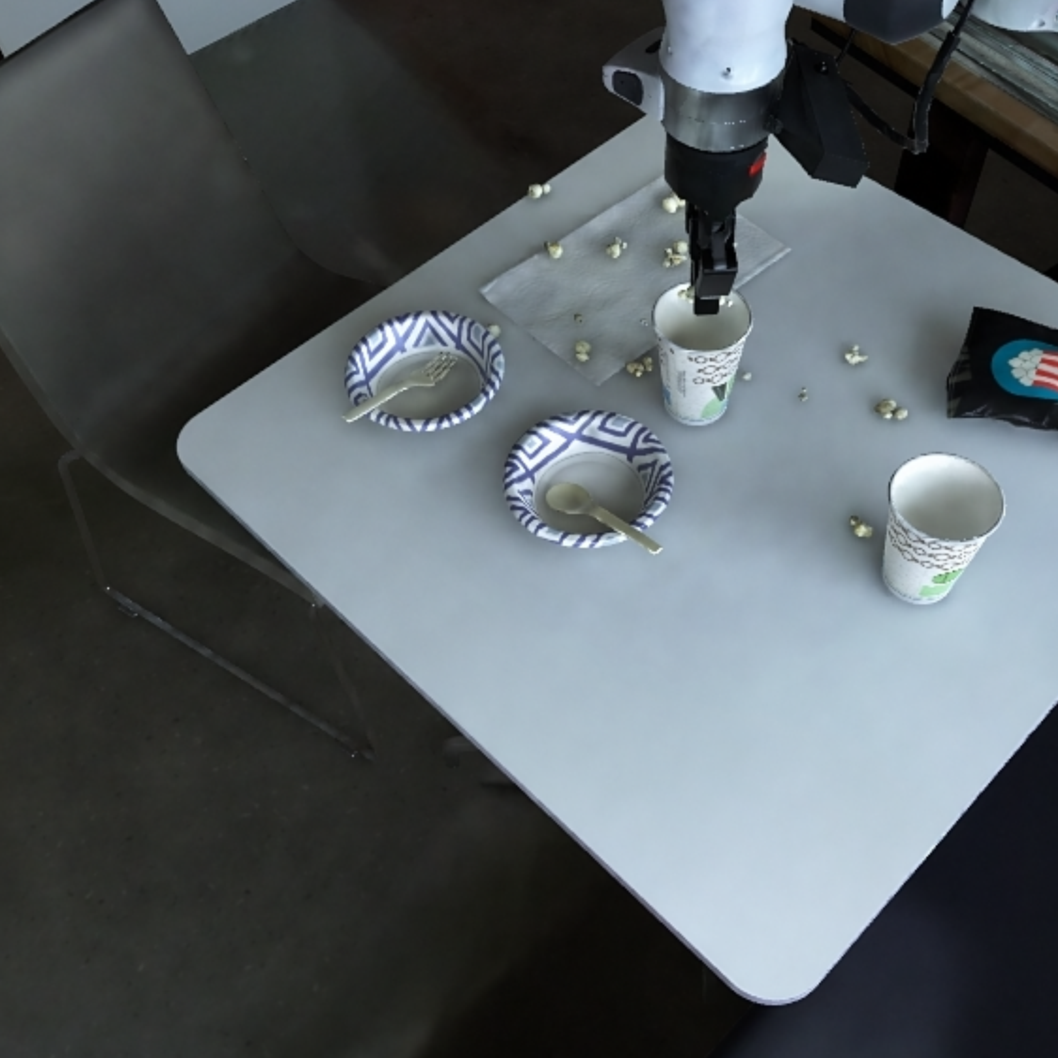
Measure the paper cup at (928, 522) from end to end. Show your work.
Actual size ≈ 12.5 cm
Opposite edges: (884, 579), (975, 462)
Size in pixels = √((975 - 884)² + (579 - 462)²) = 148 px
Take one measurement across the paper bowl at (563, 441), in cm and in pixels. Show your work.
Actual size ≈ 15.1 cm
Opposite edges: (502, 479), (673, 479)
Size in pixels = 673 - 502 = 171 px
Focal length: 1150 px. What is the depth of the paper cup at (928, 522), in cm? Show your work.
Depth = focal length × actual size / size in pixels = 1150 × 12.5 / 148 = 97.1 cm
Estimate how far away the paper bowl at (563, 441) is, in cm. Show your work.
Depth = focal length × actual size / size in pixels = 1150 × 15.1 / 171 = 101.5 cm
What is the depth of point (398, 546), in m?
1.016
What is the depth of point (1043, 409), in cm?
104.4
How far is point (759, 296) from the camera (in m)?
1.176
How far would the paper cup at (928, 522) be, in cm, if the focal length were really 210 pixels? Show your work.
Depth = focal length × actual size / size in pixels = 210 × 12.5 / 148 = 17.7 cm
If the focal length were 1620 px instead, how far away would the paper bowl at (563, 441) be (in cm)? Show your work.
Depth = focal length × actual size / size in pixels = 1620 × 15.1 / 171 = 143.1 cm
